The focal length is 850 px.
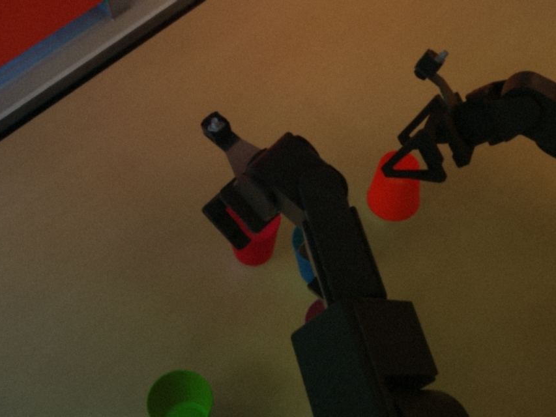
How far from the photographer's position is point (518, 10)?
1429mm

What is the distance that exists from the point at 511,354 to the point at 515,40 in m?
0.55

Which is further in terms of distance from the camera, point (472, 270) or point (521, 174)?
point (521, 174)

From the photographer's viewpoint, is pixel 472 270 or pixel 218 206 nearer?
pixel 218 206

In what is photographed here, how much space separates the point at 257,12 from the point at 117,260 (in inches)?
20.23

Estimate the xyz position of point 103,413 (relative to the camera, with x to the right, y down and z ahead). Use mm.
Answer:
(-217, 255, 1061)

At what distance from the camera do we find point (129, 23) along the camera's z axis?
137.8 cm

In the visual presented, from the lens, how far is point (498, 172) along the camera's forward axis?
4.105 feet

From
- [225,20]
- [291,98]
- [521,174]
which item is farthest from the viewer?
[225,20]

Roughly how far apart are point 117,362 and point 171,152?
0.34 meters

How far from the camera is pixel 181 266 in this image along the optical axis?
3.847ft

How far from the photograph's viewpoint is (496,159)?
1.26m

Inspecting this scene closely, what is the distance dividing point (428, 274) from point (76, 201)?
1.677 ft

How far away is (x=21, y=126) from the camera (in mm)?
1309

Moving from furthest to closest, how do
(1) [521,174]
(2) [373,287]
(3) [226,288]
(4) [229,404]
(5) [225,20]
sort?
(5) [225,20] > (1) [521,174] > (3) [226,288] > (4) [229,404] > (2) [373,287]

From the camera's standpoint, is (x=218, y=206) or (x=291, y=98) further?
(x=291, y=98)

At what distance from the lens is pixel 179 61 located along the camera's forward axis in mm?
1377

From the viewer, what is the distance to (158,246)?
1.19m

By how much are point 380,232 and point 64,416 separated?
48.7 cm

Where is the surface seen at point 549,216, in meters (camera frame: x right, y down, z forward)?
(0.385, 0.012, 1.209)

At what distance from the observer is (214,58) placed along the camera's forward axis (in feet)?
4.53

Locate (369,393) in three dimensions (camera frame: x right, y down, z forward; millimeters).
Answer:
(78, 156, 721)

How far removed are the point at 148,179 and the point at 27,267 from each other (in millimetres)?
213
